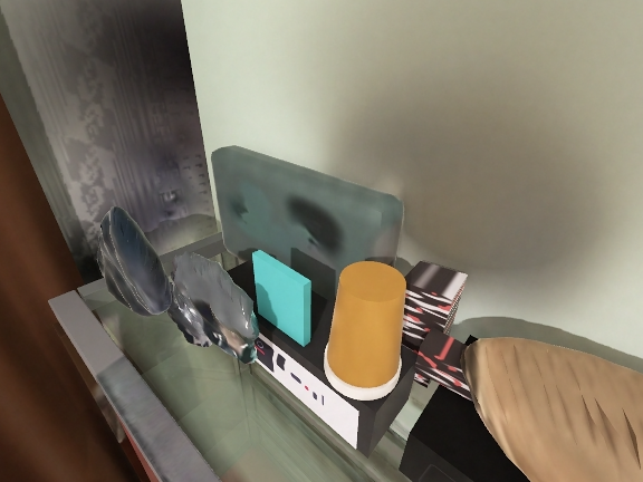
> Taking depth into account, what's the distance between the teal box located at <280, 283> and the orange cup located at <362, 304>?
From the teal box located at <280, 283> to the orange cup located at <362, 304> it is 0.141 m.
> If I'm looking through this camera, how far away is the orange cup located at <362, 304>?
In camera coordinates, the orange cup located at <362, 304> has a depth of 0.322 m.
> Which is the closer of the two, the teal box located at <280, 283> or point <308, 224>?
Measured from the camera, the closer of the teal box located at <280, 283> and point <308, 224> is the teal box located at <280, 283>.
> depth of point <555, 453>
In this image, the depth of point <555, 453> is roughly 0.274 m.
